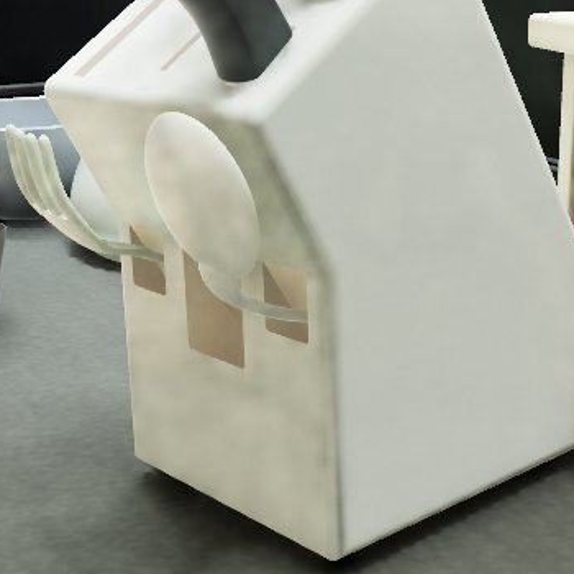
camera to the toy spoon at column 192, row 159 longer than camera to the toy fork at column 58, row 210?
Nope.
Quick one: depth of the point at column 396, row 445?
25.3 cm.
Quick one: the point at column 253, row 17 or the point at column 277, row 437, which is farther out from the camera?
The point at column 277, row 437.
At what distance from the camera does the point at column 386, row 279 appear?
24.0 cm.
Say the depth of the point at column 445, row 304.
25.5 cm.
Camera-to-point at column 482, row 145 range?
25.3 cm.
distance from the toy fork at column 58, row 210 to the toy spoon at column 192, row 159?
5.3 cm.
